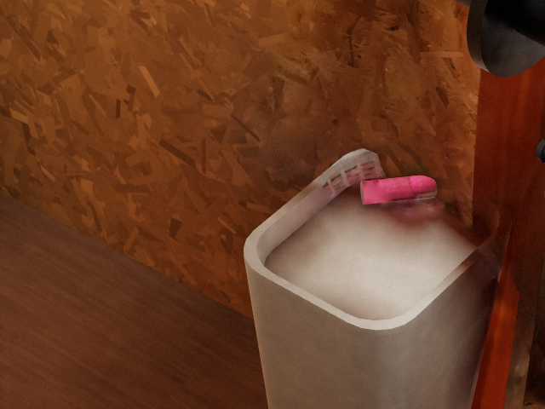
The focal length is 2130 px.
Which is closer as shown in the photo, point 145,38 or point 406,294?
point 406,294

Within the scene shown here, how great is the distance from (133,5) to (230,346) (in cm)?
55.8

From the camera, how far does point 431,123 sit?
2817 millimetres

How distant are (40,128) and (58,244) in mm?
200

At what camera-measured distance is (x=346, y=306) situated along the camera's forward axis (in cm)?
273.6

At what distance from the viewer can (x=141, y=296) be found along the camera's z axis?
3.324m

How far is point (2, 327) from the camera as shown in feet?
10.742

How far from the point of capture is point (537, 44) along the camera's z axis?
6.241 ft

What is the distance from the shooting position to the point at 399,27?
274.7 centimetres

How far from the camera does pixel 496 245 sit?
9.124ft

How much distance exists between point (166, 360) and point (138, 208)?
249 millimetres

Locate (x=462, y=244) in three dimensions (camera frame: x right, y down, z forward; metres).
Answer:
(0.252, 0.054, 2.823)

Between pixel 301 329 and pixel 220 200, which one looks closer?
pixel 301 329

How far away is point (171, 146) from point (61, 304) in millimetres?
338

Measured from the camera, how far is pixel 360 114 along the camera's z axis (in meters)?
2.883

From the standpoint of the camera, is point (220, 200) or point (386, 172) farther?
point (220, 200)

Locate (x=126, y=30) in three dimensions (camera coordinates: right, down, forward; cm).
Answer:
(-21.1, -25.1, 306.9)
